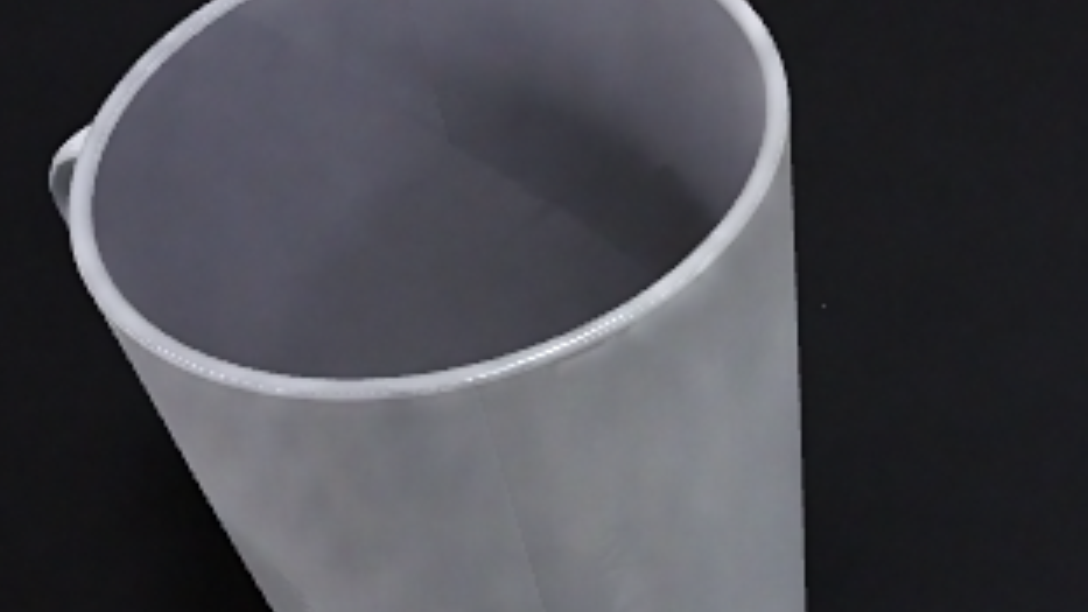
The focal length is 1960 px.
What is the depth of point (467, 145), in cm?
27.6
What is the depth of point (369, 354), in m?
0.291
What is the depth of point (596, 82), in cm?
26.5
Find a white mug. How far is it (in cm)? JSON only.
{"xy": [561, 323], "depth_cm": 30.0}
